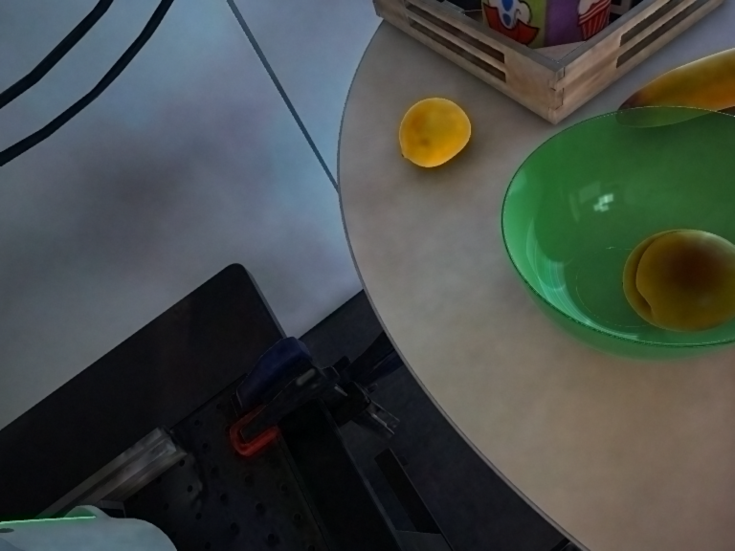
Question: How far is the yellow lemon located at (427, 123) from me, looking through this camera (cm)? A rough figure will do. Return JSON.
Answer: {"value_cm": 37}

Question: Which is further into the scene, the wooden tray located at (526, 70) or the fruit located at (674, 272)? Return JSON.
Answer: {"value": "wooden tray"}

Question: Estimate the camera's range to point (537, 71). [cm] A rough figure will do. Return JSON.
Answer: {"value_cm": 37}

